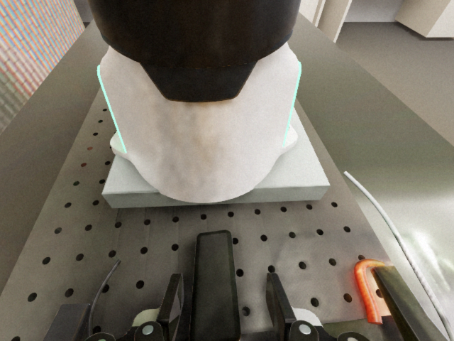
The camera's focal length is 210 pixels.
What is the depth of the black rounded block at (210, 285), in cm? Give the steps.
Real span ≈ 3.0 cm
Opposite edges: (193, 285), (236, 285)
Apparent span = 236 − 193 = 43 px
Depth = focal length × real span / apparent span = 210 × 3.0 / 43 = 14.7 cm
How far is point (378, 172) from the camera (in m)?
0.255
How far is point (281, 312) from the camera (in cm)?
10.9
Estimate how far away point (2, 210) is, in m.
0.216
